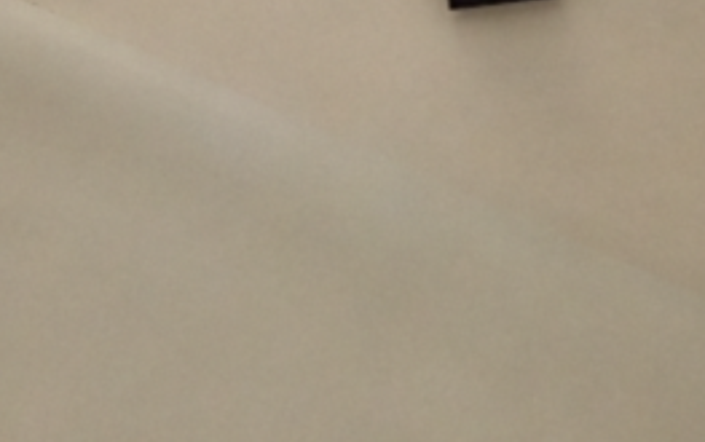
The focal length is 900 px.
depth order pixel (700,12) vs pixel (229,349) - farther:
pixel (700,12)
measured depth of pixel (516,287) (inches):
14.6
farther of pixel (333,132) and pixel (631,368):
pixel (333,132)
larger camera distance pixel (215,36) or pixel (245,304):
pixel (215,36)
